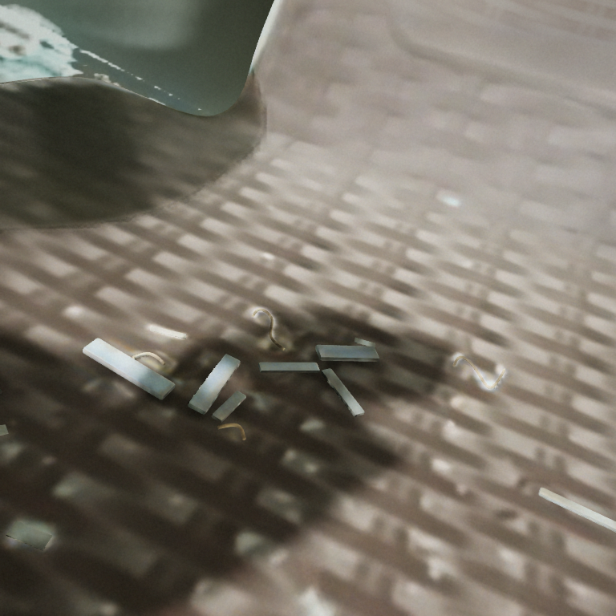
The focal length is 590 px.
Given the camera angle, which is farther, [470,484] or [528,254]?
[528,254]

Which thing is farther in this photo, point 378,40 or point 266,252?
point 378,40

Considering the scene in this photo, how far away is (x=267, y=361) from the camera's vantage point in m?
0.206

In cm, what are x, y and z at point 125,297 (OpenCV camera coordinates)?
(-6.3, -0.3, 20.5)

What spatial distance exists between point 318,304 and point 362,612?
12.6 cm

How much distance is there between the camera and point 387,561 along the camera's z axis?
0.152 m

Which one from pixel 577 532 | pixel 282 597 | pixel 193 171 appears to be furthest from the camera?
pixel 193 171

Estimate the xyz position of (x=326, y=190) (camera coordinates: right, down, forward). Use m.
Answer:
(0.009, -0.059, 0.297)

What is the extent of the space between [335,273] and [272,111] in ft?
0.369

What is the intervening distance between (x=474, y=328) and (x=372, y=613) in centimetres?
13.8

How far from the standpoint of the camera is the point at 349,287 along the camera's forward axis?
254mm

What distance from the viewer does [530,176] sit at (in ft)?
0.971

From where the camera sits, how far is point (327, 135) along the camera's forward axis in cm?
31.5

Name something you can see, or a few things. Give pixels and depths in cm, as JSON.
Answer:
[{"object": "flat rectangular strip", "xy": [137, 371], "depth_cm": 17.6}, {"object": "thin white strip", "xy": [583, 512], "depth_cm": 17.7}]

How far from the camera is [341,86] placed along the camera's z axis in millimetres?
308

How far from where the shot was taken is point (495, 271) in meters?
0.276

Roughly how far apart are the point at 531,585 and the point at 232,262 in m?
0.156

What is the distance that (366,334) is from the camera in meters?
0.234
